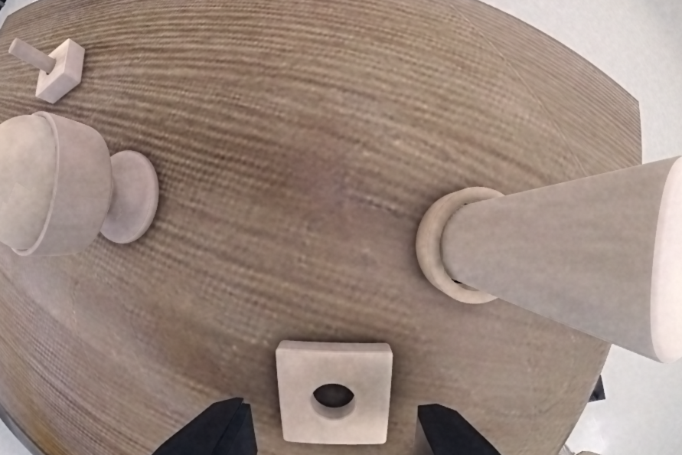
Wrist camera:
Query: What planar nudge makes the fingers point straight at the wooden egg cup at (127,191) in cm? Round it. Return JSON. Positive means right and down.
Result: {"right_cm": -9, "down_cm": -8}
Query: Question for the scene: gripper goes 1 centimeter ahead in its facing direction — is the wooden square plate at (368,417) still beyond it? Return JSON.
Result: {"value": true}
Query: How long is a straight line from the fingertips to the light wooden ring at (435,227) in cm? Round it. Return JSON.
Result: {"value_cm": 8}
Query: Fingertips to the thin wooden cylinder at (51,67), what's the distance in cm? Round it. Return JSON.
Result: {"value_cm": 23}
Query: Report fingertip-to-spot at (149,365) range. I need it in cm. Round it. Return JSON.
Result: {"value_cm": 10}
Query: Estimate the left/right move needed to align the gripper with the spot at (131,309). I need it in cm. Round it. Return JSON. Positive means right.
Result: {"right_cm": -10}
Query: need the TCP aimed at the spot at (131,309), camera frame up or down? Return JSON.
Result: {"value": "up"}
